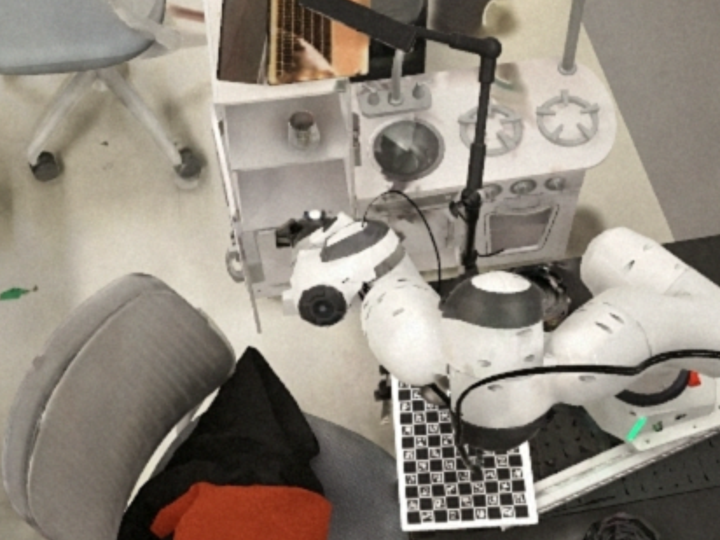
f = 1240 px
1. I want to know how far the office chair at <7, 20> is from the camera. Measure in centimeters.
283 centimetres.
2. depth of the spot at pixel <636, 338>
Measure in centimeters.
149 centimetres.
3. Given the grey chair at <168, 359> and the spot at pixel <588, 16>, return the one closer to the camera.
The grey chair at <168, 359>.
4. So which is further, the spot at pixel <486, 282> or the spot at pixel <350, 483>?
The spot at pixel <350, 483>.
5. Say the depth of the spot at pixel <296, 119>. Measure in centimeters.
248 centimetres.
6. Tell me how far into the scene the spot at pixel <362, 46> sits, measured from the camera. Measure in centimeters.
232 centimetres.
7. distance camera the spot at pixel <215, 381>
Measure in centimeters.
222 centimetres.
